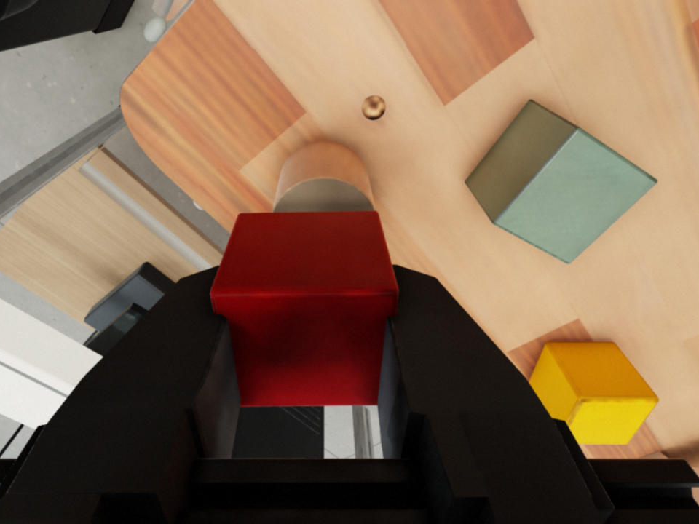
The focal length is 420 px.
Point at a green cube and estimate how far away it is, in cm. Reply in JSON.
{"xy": [526, 170], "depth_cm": 10.8}
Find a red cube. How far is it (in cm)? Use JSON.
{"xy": [282, 298], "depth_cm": 6.6}
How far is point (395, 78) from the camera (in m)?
0.118
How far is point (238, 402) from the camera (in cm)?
7.7
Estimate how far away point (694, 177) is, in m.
0.134
